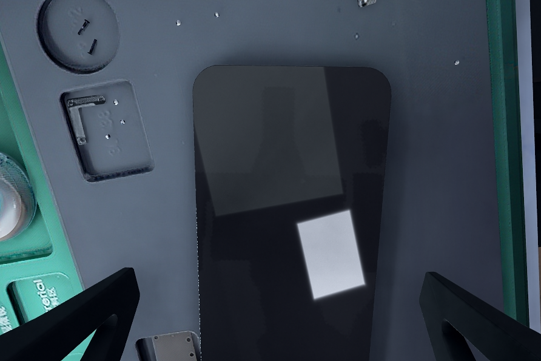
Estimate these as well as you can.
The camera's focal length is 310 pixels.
Say the move that gets the fingers lined up with the surface at <155, 78>.
Roughly 50 millimeters left and 61 millimeters up.
Say the move that gets the fingers lined up with the small l-shaped bracket at pixel <80, 134>.
Roughly 84 millimeters left and 39 millimeters up.
Say the move that gets the fingers lined up with the surface at <23, 42>.
Roughly 101 millimeters left and 74 millimeters up.
